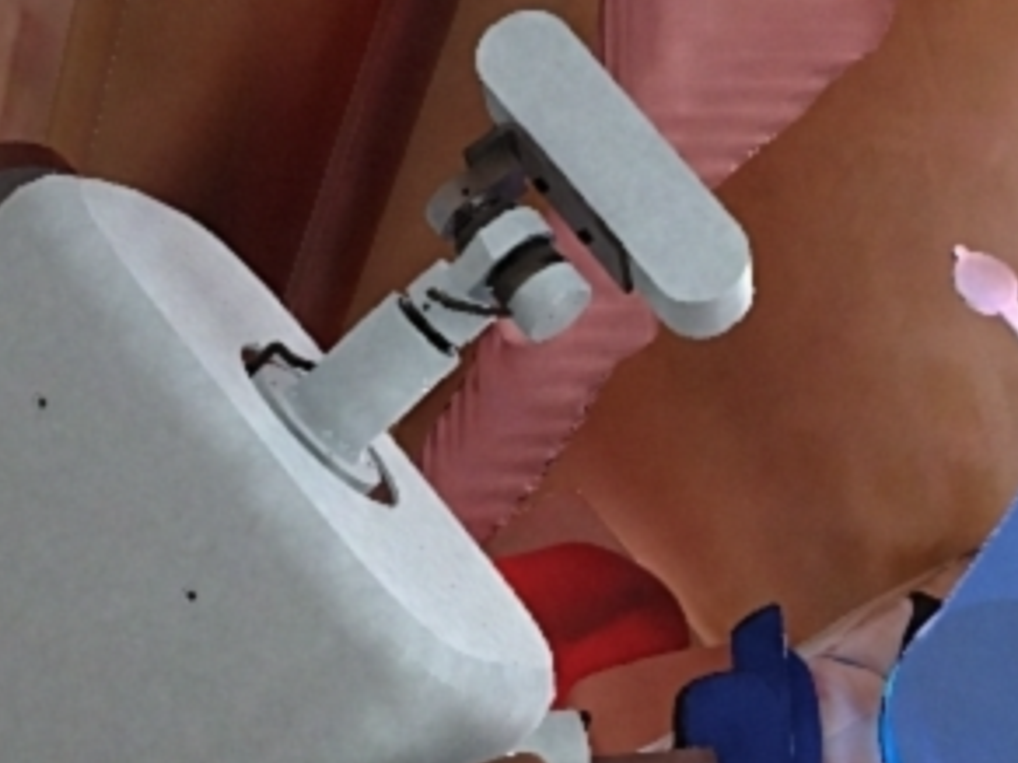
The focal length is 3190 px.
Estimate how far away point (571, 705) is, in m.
2.297
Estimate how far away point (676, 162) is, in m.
1.313
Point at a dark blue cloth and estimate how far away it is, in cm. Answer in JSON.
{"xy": [764, 687], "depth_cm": 197.3}
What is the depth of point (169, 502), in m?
1.239
